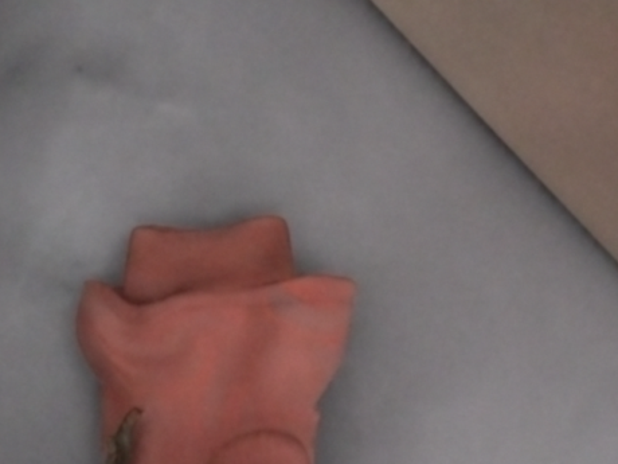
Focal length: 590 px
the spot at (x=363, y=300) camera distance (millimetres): 230
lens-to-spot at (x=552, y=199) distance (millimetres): 244
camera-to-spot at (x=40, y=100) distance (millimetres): 219
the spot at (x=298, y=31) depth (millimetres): 236
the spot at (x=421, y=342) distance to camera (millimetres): 231
